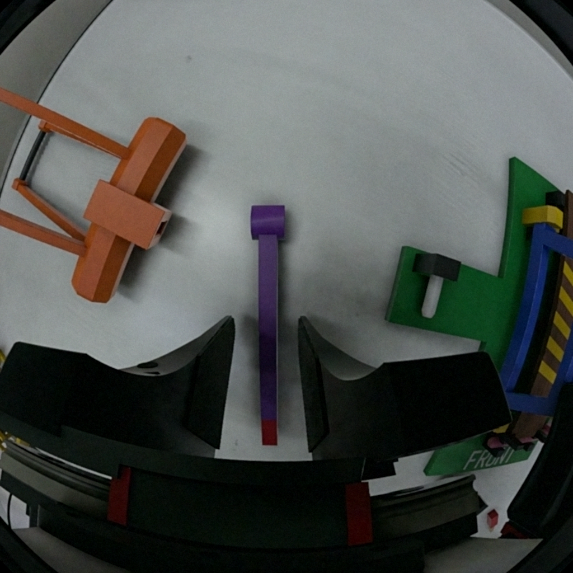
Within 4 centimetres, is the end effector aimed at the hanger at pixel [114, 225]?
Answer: No
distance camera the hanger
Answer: Roughly 11.9 centimetres
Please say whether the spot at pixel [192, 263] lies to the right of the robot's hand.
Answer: No
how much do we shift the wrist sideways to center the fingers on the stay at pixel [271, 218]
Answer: 0.5 centimetres right
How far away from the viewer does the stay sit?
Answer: Roughly 13.8 centimetres
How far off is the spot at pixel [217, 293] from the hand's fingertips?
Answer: Roughly 3.8 centimetres
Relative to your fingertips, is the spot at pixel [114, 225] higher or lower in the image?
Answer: Higher
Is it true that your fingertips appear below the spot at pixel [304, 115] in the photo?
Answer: Yes
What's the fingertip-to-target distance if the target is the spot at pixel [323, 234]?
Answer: Roughly 5.9 centimetres
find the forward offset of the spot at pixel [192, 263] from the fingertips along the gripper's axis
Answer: Roughly 3.4 centimetres
